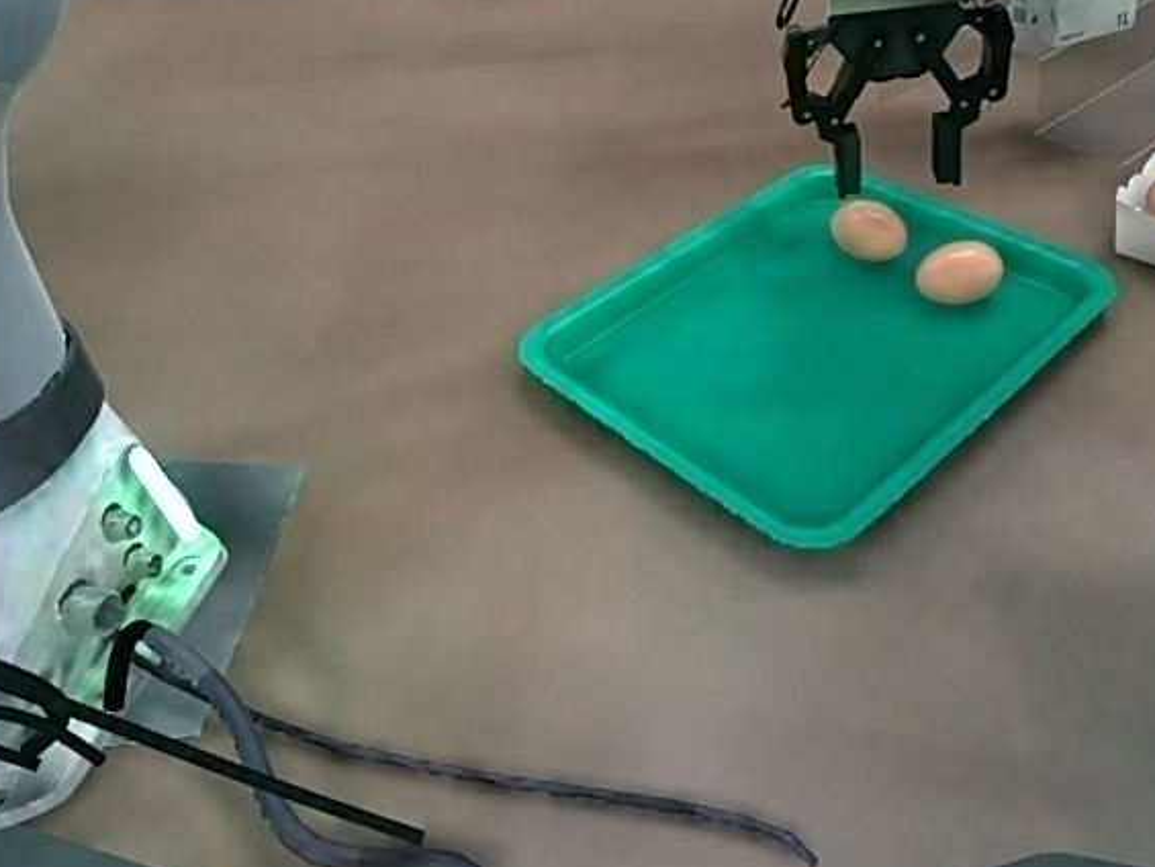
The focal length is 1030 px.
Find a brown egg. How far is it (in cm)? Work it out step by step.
Position in the image: (949, 279)
Endpoints: (915, 272), (1001, 272)
Span in pixels = 1001 − 915 = 86 px
True span ≈ 5.5 cm
Distance from the camera = focal length × true span ÷ span in pixels = 1030 × 5.5 ÷ 86 = 65.9 cm
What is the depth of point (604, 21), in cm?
116.8
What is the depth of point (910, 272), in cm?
74.0
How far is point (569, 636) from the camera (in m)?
0.523
